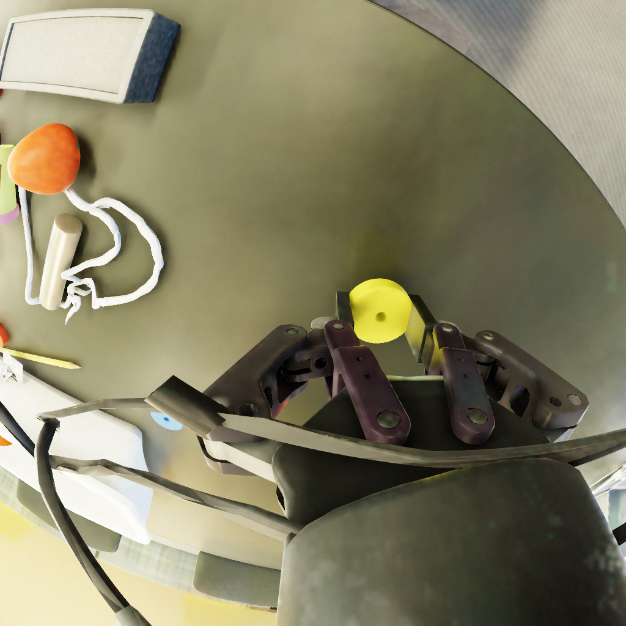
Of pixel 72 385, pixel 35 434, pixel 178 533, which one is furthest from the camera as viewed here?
pixel 178 533

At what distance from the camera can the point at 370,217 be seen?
164 mm

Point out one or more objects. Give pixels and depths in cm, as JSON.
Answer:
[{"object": "white cable", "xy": [117, 204], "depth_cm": 16.0}, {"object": "yellow disc", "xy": [387, 299], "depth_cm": 15.5}, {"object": "yellow pencil", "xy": [14, 352], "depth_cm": 26.3}, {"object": "beige cylinder", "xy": [66, 231], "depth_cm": 15.7}]

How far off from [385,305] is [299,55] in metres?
0.136

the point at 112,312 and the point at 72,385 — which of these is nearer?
the point at 112,312

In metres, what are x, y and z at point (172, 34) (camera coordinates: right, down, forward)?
(-0.072, -0.142, 0.103)

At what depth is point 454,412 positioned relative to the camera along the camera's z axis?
78mm

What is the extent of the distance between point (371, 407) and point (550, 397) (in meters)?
0.067

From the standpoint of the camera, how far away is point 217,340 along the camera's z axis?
0.732 feet

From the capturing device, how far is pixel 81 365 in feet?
0.861

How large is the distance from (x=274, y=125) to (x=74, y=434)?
1.166 feet

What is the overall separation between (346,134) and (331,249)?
0.215 ft

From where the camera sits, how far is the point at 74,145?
0.125 metres

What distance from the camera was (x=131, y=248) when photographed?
184 millimetres

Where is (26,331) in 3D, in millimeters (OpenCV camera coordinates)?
(-319, 20, 245)

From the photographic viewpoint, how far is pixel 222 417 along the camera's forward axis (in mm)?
60

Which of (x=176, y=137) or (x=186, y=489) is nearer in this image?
(x=186, y=489)

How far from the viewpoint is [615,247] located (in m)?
0.150
